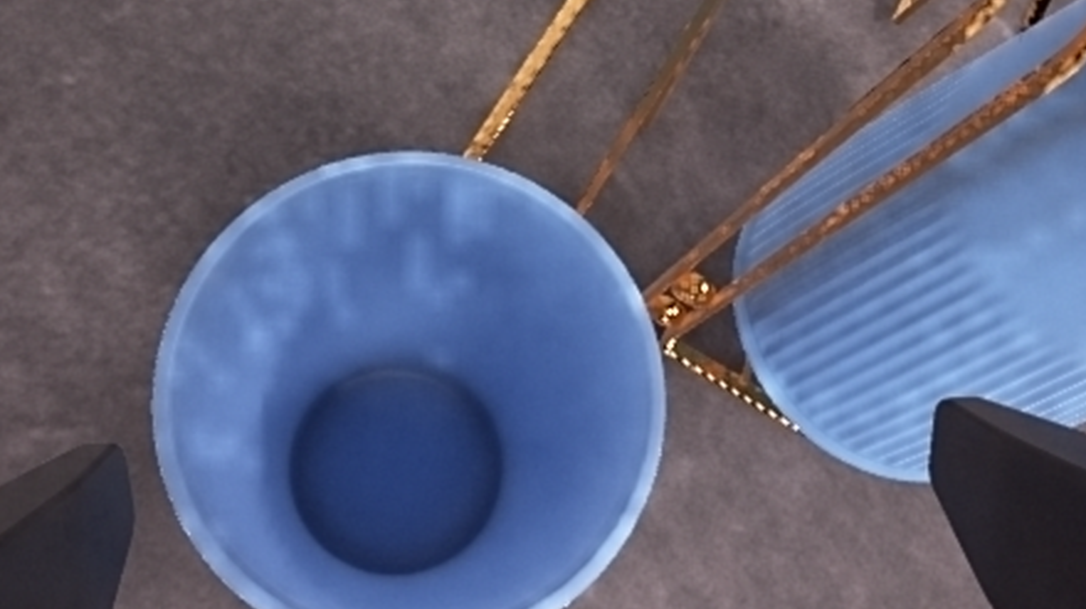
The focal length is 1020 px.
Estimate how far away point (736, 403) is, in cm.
28.5
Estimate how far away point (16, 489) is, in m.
0.093
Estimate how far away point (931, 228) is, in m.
0.181
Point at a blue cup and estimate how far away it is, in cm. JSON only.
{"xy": [462, 417], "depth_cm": 27.0}
